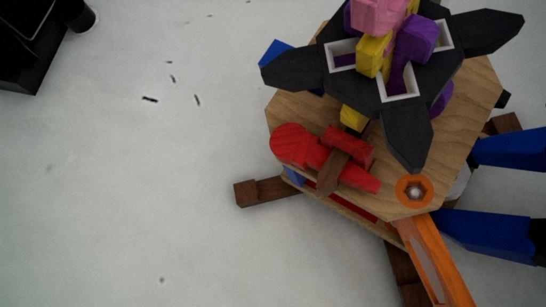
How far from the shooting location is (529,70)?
26.6cm

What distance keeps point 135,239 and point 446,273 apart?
7.70 inches

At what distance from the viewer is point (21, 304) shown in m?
0.274

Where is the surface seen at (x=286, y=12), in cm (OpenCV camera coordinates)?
(1.0, -10.8, 31.6)

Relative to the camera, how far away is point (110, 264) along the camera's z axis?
0.895ft

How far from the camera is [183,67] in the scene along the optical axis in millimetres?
316

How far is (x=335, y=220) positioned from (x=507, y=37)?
0.150 metres

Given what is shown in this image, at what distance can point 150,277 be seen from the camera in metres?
0.265

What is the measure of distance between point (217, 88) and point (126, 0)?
126mm

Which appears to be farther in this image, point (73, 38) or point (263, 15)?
point (73, 38)

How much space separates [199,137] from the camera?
293mm

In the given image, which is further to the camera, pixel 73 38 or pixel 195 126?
pixel 73 38

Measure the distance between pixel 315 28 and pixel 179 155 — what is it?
136 millimetres

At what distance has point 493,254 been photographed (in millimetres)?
189

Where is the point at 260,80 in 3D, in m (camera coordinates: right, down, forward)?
(-0.009, -0.053, 0.300)

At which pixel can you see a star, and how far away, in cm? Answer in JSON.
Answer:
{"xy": [411, 131], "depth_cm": 12.8}

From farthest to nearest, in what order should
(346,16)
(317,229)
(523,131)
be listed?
(317,229)
(523,131)
(346,16)

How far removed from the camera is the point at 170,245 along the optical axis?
26.9cm
